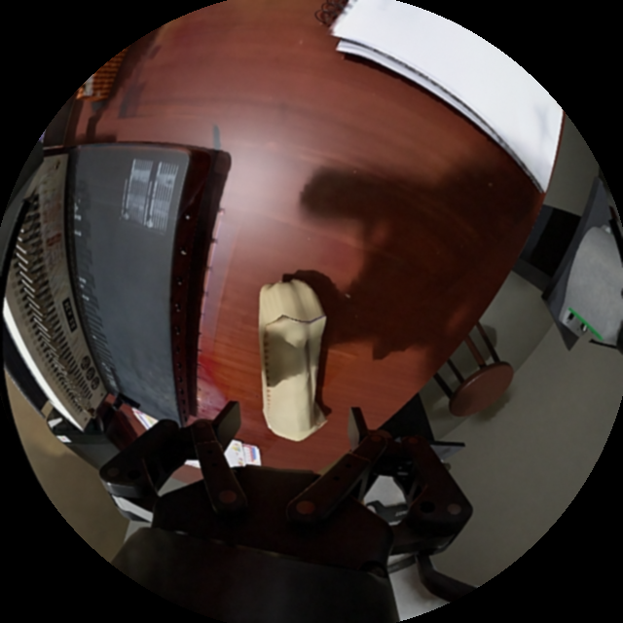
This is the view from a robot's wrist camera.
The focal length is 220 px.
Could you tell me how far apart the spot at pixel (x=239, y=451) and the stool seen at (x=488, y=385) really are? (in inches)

~35.2in

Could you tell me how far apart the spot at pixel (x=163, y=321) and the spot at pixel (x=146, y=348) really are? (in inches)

~2.0in

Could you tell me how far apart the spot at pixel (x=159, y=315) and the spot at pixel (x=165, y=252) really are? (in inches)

~2.3in

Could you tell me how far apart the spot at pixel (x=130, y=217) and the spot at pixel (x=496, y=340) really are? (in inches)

~67.0in

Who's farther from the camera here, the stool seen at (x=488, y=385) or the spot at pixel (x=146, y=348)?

the stool seen at (x=488, y=385)

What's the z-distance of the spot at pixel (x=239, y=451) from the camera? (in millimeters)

~358mm

